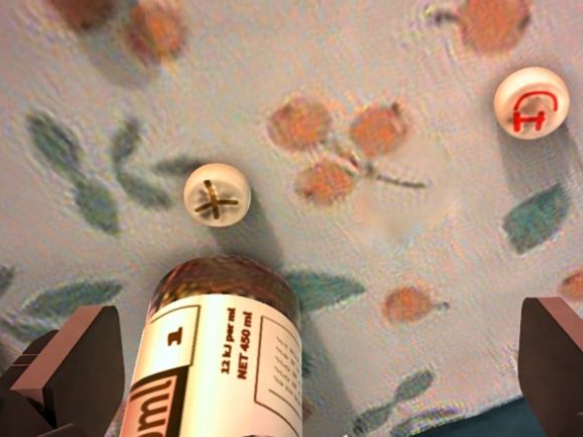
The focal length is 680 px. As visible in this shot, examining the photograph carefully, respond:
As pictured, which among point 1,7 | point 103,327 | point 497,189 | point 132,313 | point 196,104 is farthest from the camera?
point 132,313

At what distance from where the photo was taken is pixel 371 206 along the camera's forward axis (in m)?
0.263

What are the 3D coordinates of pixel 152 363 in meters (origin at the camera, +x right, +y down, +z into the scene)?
(-0.049, 0.051, 0.242)

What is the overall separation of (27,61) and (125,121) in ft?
0.117

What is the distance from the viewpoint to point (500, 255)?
27.9cm

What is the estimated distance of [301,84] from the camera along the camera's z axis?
22.9 centimetres

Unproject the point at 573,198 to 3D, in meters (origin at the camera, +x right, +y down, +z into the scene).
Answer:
(0.109, -0.008, 0.259)

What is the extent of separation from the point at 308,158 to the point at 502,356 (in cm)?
15.1

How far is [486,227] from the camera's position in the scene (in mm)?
269

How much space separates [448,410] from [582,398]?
0.250 m

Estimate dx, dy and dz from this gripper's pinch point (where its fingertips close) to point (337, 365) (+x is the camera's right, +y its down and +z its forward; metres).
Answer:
(0.016, 0.046, 0.177)

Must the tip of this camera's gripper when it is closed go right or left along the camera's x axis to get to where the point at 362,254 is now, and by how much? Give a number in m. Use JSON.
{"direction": "right", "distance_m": 0.023}

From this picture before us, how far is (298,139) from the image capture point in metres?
0.243

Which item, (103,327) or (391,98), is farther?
(391,98)

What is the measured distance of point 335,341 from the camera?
1.037 feet

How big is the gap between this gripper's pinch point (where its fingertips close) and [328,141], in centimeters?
10.6

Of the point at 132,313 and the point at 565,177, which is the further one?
the point at 132,313

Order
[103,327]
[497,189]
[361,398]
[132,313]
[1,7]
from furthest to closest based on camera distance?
[361,398], [132,313], [497,189], [1,7], [103,327]

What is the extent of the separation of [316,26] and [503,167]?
0.090m

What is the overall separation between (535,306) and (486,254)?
14.9 cm

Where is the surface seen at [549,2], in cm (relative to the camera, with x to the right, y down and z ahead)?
(8.0, -6.8, 20.9)

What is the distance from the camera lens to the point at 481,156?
0.247m

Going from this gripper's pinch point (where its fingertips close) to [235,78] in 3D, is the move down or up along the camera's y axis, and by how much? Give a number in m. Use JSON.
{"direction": "up", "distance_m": 0.072}

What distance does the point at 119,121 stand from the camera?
239mm

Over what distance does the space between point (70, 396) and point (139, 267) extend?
17.0 centimetres

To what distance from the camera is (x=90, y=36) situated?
21.8cm

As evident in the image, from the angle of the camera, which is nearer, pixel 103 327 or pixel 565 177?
pixel 103 327
